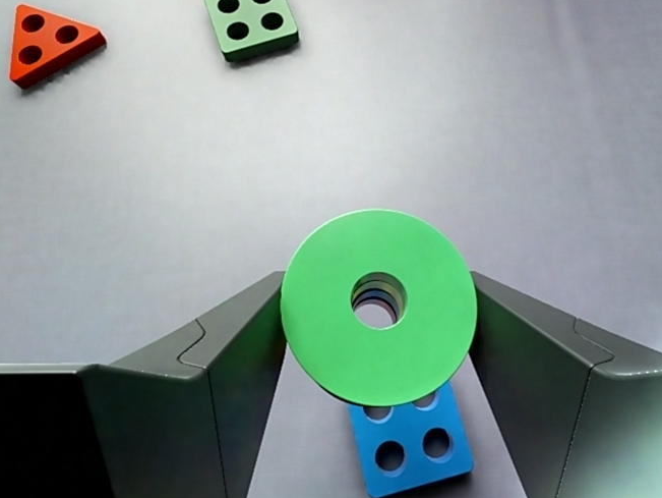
(1) Looking at this photo, what's the depth of the blue square at pixel (420,468) in inches? A rough figure will do. Digits only.
Solution: 6
(2) Depth reading at the surface at (429,448) in inches? A rough figure will do. Digits only.
Solution: 7
(3) Give me the range from the camera to the red triangle at pixel (20,75). Report lengths in inches. A rough figure will do. Digits only.
Solution: 9
